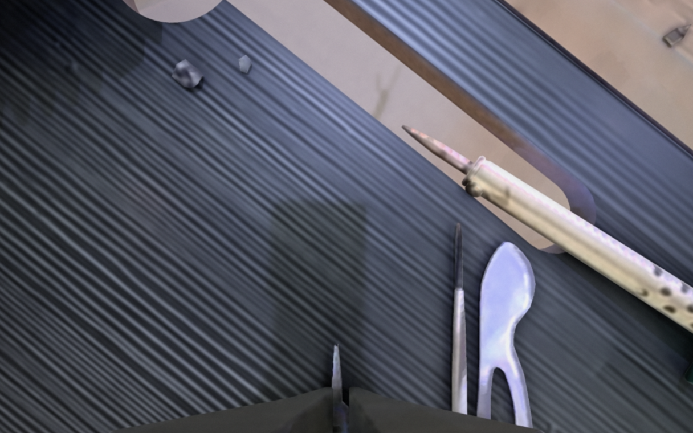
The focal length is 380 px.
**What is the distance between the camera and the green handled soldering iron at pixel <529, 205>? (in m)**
about 0.102 metres

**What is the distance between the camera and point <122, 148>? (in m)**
about 0.109 metres

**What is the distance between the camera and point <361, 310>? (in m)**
about 0.109 metres

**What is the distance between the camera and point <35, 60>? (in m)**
about 0.110 metres

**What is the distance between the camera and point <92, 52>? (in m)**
about 0.109 metres

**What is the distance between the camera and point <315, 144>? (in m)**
about 0.109 metres

